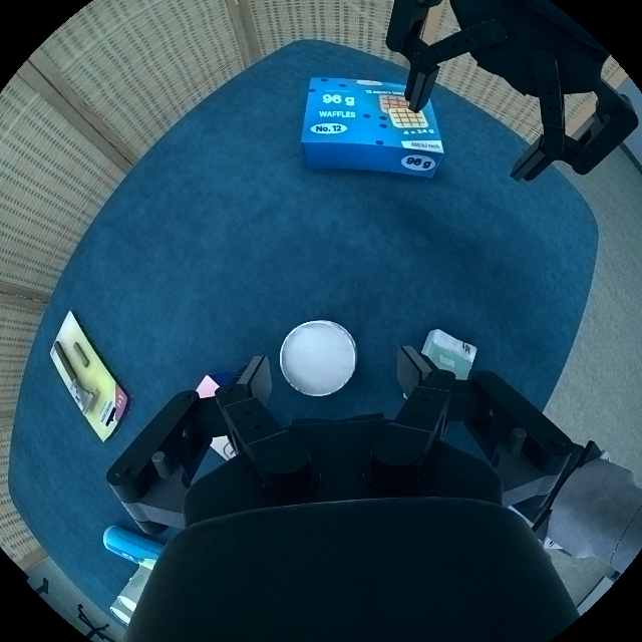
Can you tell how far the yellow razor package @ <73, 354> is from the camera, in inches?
11.0 in
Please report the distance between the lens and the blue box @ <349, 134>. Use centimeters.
24.9 cm
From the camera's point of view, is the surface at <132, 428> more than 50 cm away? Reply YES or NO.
NO
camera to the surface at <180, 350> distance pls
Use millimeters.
280 mm
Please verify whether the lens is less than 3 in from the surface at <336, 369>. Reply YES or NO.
NO
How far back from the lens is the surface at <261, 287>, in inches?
11.2 in
